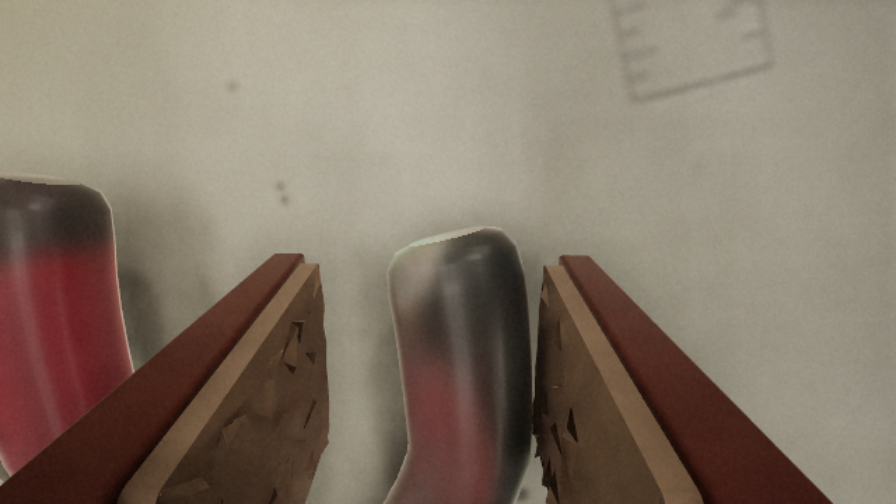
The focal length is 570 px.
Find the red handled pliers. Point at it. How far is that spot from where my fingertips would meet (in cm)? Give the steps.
Where the fingertips would meet: pixel (431, 349), depth ≈ 6.9 cm
Red handled pliers: pixel (486, 359), depth ≈ 6.1 cm
Forward = object depth − fingertip depth = 6.1 − 6.9 = -0.8 cm
Right of the fingertips ≈ 0.6 cm
Down from the fingertips ≈ 0.0 cm
Distance = √(forward² + right² + down²) = √((-0.8)² + 0.6² + 0.0²) = 1.0 cm
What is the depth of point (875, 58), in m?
0.081
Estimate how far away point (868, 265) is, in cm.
8.5
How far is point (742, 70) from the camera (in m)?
0.083
